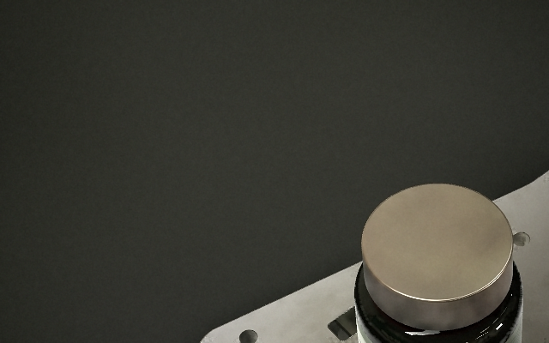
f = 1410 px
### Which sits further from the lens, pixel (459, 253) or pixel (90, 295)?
pixel (90, 295)

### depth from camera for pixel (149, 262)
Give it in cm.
69.0 centimetres

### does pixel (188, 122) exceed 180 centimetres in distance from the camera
no

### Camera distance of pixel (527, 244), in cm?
64.9 centimetres

